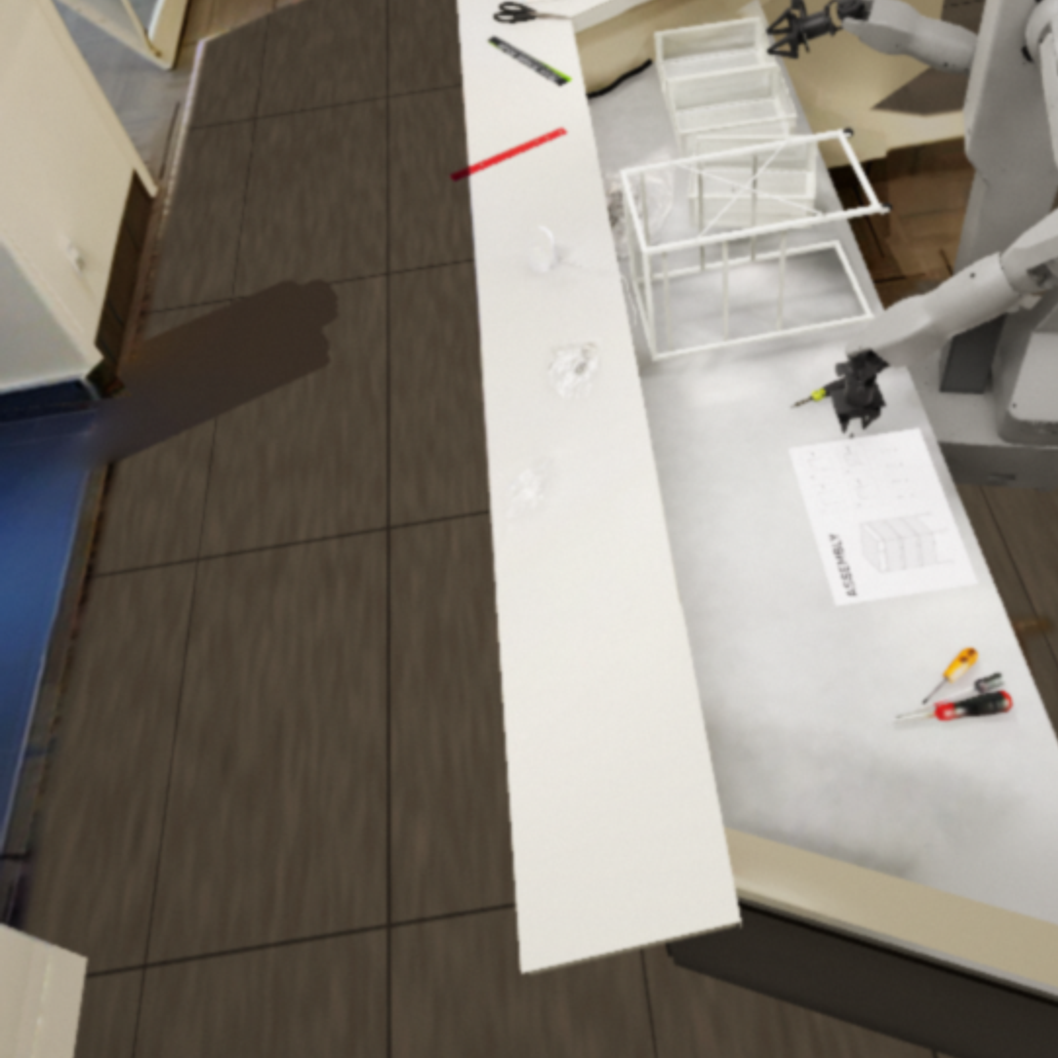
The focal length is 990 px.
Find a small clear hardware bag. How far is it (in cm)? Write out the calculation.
Location: (569, 381)
Opposite edges: (546, 369), (599, 369)
Size in pixels = 599 − 546 = 53 px
Real size ≈ 10.3 cm
Depth = focal length × real size / size in pixels = 990 × 10.3 / 53 = 192.4 cm
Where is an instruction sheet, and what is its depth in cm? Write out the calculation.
Location: (889, 506)
Opposite edges: (815, 536), (944, 497)
Size in pixels = √((944 − 815)² + (536 − 497)²) = 135 px
Real size ≈ 28.9 cm
Depth = focal length × real size / size in pixels = 990 × 28.9 / 135 = 211.9 cm
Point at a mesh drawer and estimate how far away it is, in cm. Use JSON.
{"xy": [686, 43], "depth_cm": 303.9}
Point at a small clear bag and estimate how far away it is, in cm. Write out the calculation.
Location: (529, 488)
Opposite edges: (503, 513), (554, 467)
Size in pixels = √((554 − 503)² + (513 − 467)²) = 69 px
Real size ≈ 12.7 cm
Depth = focal length × real size / size in pixels = 990 × 12.7 / 69 = 182.2 cm
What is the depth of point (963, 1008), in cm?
176.8
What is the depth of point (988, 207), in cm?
231.3
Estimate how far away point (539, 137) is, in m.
2.38
